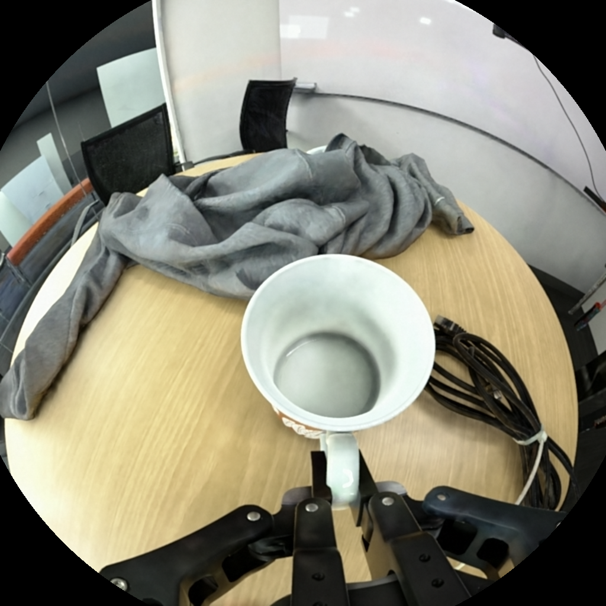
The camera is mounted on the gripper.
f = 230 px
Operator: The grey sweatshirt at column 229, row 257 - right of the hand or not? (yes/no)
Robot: no
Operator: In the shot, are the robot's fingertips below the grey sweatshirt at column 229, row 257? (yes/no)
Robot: yes
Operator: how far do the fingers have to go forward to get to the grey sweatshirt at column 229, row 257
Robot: roughly 0.077 metres
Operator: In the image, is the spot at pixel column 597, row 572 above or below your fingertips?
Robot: below
